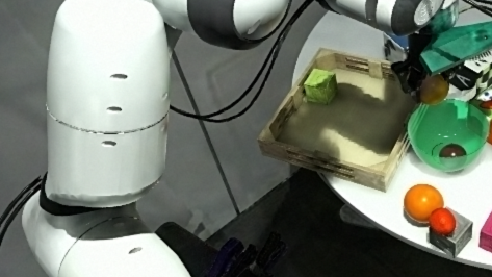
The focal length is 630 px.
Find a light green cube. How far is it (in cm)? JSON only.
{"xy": [324, 83], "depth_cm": 137.0}
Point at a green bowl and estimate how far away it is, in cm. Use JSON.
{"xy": [466, 125], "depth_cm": 124.9}
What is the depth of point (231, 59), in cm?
176.1
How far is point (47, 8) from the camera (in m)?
1.344
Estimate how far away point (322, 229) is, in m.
2.056
